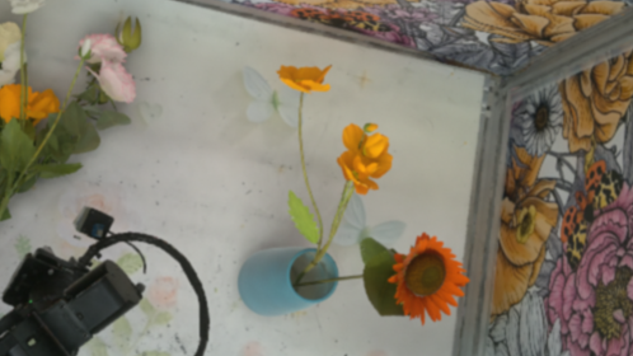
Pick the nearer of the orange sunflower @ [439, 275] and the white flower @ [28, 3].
the orange sunflower
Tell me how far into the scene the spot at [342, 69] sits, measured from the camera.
1.61 m
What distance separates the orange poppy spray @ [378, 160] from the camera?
1.20 m
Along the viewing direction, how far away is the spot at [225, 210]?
1.52 m
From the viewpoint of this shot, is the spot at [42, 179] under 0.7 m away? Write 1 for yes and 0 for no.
0
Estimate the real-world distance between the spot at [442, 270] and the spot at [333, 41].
0.57 m
